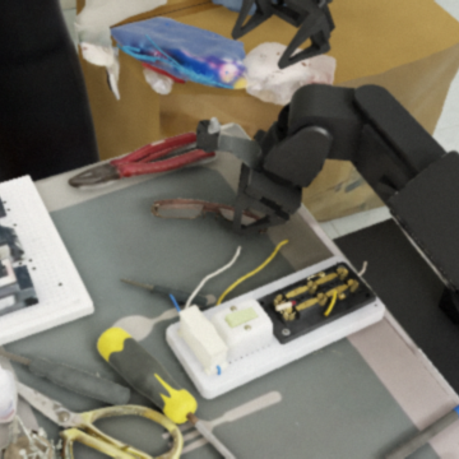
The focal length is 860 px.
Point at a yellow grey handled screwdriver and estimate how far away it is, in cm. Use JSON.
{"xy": [140, 378], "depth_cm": 86.3}
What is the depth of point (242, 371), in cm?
89.0
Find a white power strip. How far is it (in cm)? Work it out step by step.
Pixel: (254, 320)
Edge pixels: (182, 364), (362, 280)
Size in the image = √((362 - 182)² + (364 - 280)²) = 199 px
True size ≈ 22.1 cm
Distance from the camera = focal length × true size / size in the image = 860 × 22.1 / 199 = 95.5 cm
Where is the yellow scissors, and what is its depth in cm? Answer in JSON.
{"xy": [49, 406], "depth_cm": 86.1}
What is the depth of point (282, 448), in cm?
84.7
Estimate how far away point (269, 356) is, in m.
0.91
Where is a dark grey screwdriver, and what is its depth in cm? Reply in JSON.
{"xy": [184, 296], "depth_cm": 96.4}
